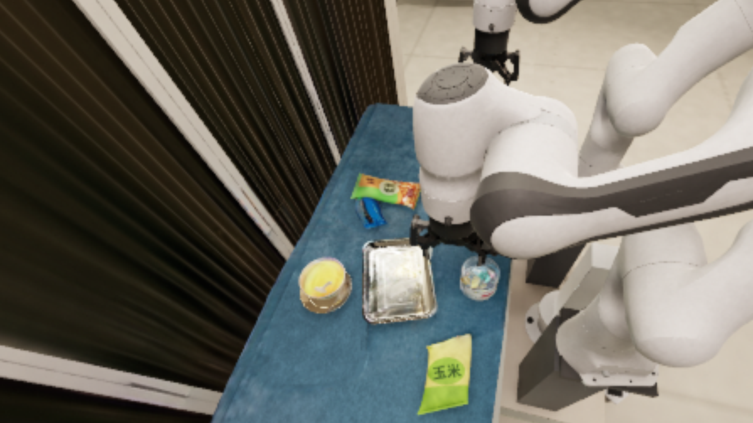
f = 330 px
For a two-finger grasp, how wide is the yellow green snack bag at x=442, y=371?
(A) 0.096 m
(B) 0.170 m
A
camera to the clear plastic jar at x=470, y=278 distance pls
(A) 0.842 m
(B) 1.668 m
A
How far is it from the clear plastic jar at x=470, y=278 over to the yellow green snack bag at x=442, y=371?
(A) 0.234 m
(B) 1.060 m
(C) 0.641 m
(D) 0.387 m
A
